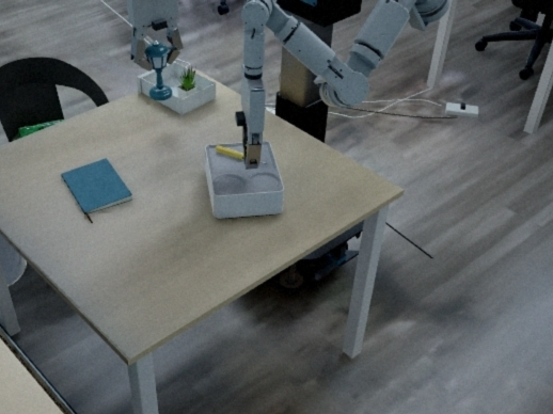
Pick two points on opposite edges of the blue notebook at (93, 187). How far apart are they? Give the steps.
Physical span ≈ 15.8 cm
Endpoints: (75, 199), (118, 173)
Span in the image = √((118 - 75)² + (199 - 173)²) = 50 px
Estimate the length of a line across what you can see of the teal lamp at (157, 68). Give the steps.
Physical span ≈ 18.9 cm
Endpoints: (157, 41), (159, 100)
Span in the image = √((159 - 157)² + (100 - 41)²) = 59 px
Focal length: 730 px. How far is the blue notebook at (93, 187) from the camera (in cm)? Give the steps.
Distance = focal length × physical span / span in the image = 730 × 15.8 / 50 = 230.7 cm
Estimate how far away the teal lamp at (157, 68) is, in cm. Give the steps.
Distance = focal length × physical span / span in the image = 730 × 18.9 / 59 = 233.8 cm
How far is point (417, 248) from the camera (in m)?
3.128
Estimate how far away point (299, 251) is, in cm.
198.5
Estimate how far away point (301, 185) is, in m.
2.208
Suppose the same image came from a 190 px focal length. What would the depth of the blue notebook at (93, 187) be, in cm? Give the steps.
Distance = focal length × physical span / span in the image = 190 × 15.8 / 50 = 60.0 cm
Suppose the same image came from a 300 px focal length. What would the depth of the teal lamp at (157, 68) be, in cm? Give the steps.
Distance = focal length × physical span / span in the image = 300 × 18.9 / 59 = 96.1 cm
